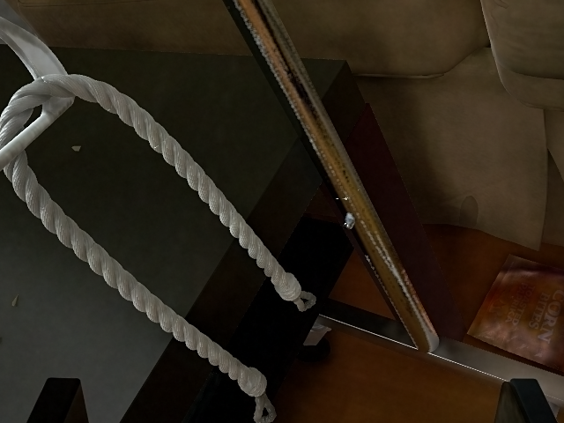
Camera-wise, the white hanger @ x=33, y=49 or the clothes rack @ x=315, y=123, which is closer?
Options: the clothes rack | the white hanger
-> the white hanger
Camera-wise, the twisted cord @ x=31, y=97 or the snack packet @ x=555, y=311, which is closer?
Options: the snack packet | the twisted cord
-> the twisted cord
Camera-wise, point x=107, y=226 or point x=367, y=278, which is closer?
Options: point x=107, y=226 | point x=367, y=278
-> point x=107, y=226
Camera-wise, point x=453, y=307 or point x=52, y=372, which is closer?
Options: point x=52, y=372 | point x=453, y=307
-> point x=52, y=372
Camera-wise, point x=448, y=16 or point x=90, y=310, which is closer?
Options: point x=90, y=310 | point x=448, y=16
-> point x=90, y=310
